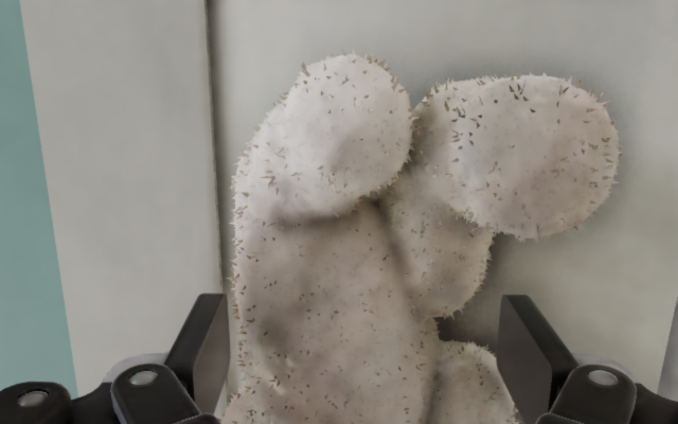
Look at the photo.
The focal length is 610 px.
Camera distance of point column 298, row 93, in cm?
=> 13.2 centimetres
I'm wondering how far point column 417, row 260 is from the white plush toy at column 321, row 202. Give it in cm.
=> 3.1 centimetres
What's the as-the-crow-flies distance from point column 438, row 190 to point column 296, row 248, in cm?
=> 3.9 centimetres
what is distance of point column 296, row 248 to the camera
Give it in cm.
=> 15.3 centimetres
